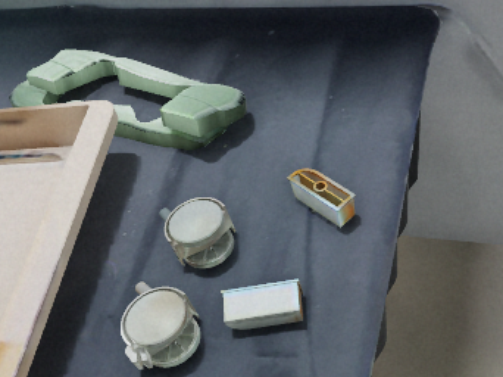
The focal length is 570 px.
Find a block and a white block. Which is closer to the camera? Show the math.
Block: pixel (312, 190), depth: about 46.8 cm
White block: pixel (266, 298), depth: about 40.3 cm
Compare the depths: 40.3 < 46.8
Closer: white block
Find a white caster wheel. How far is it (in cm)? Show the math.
Pixel: (153, 342)
Edges: (160, 287), (160, 366)
Span in the image = 366 - 287 = 79 px
Real span: about 5.5 cm
Distance = focal length * real span / span in the image = 570 * 5.5 / 79 = 39.7 cm
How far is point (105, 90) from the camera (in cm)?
62.2
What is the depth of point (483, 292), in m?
0.845
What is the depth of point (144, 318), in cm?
38.7
